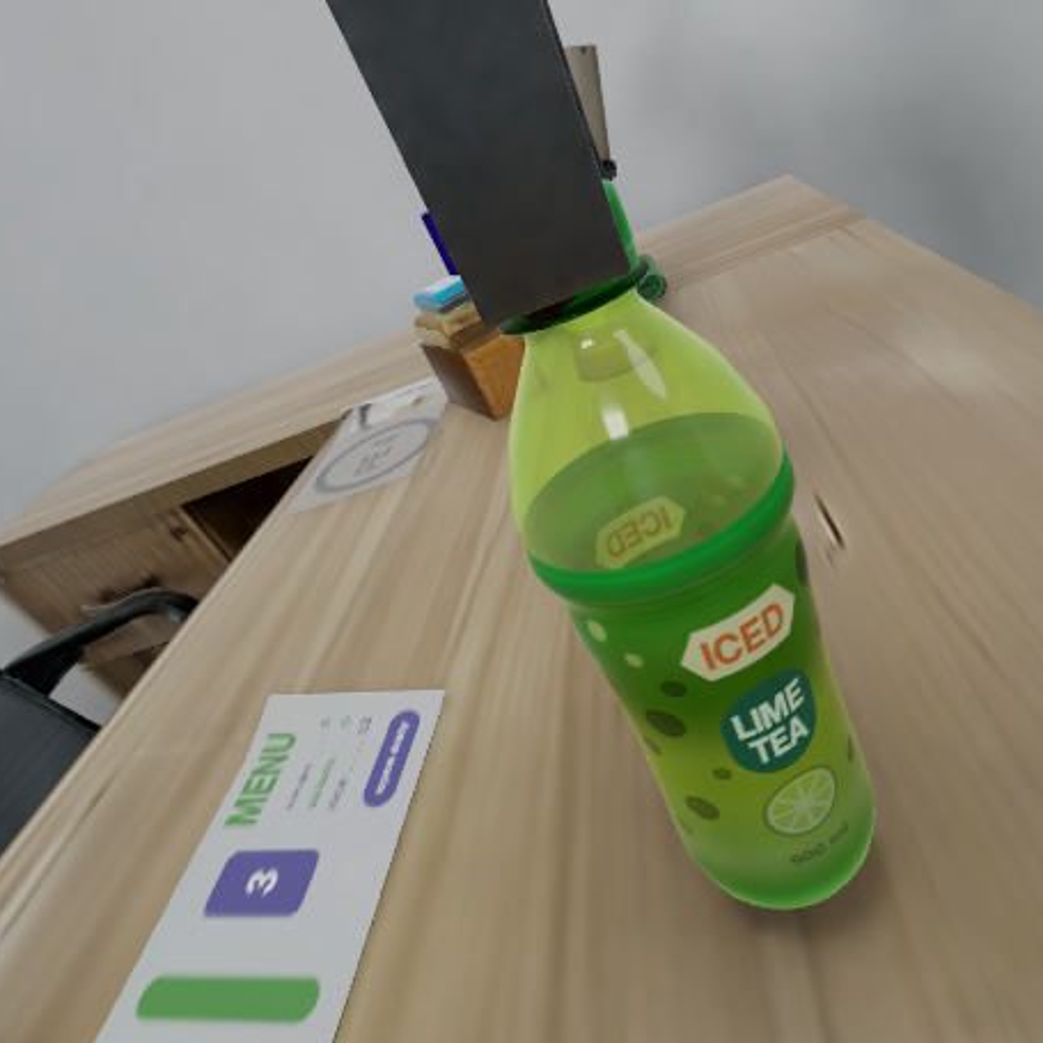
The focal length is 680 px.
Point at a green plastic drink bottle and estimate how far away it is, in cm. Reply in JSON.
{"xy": [711, 528], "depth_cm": 13.3}
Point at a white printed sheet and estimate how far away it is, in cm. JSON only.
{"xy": [214, 991], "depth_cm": 29.7}
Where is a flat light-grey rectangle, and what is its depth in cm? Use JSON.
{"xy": [372, 445], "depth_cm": 83.4}
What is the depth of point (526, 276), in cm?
11.4
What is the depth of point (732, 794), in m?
0.180
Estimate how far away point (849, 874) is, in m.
0.207
